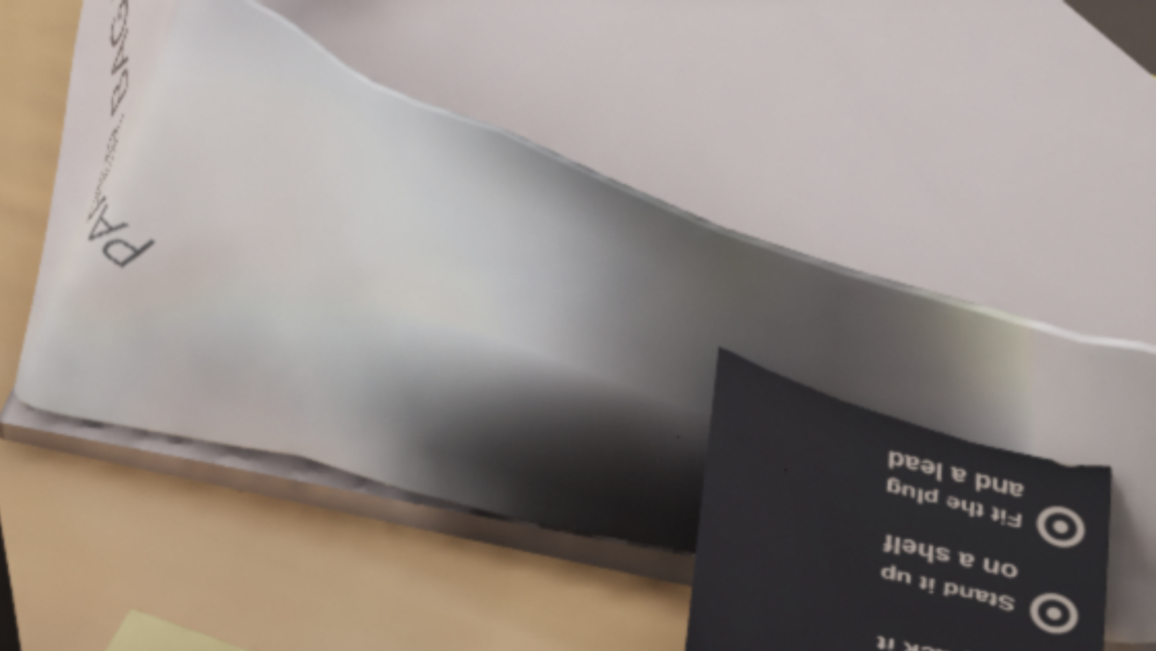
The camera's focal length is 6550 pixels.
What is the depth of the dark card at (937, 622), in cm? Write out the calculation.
Real size ~ 9.3 cm
Endpoints: (691, 594), (1104, 641)
Size in pixels = sqrt((1104 - 691)**2 + (641 - 594)**2) = 416 px
Distance = focal length * real size / size in pixels = 6550 * 9.3 / 416 = 146.4 cm
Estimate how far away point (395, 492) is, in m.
1.514
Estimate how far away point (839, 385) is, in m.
1.436
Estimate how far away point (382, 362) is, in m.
1.495
